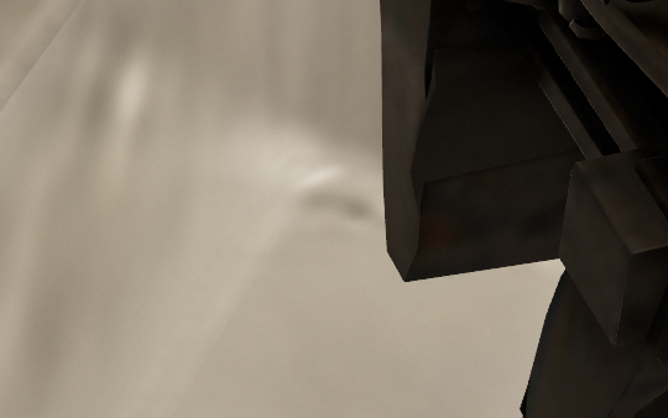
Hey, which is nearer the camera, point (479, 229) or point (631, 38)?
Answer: point (631, 38)
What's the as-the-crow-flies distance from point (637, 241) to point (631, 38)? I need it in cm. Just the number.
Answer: 2.0
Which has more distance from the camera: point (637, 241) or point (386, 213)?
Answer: point (386, 213)
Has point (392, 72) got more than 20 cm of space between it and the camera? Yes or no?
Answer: Yes.
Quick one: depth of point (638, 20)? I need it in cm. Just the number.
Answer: 35.3
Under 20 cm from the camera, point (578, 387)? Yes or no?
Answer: No.
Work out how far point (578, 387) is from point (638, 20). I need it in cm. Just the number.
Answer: 4.2
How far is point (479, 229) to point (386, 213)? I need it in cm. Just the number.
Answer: 1.2
